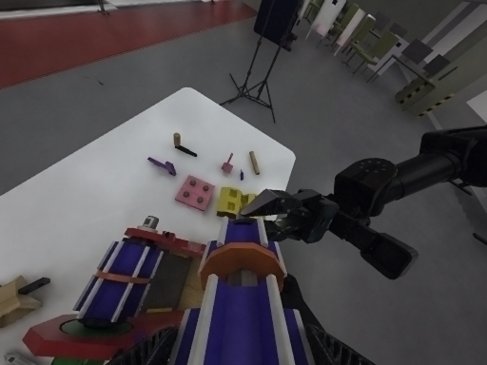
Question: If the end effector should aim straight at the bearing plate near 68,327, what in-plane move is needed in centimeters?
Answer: 19 cm to the left, 8 cm down.

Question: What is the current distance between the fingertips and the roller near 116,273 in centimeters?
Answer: 19 cm.

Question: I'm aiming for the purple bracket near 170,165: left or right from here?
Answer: Left.

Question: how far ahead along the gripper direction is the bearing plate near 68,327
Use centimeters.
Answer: 6 cm.

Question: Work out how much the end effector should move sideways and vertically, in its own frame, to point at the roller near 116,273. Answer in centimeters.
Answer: 16 cm to the left, 4 cm down.

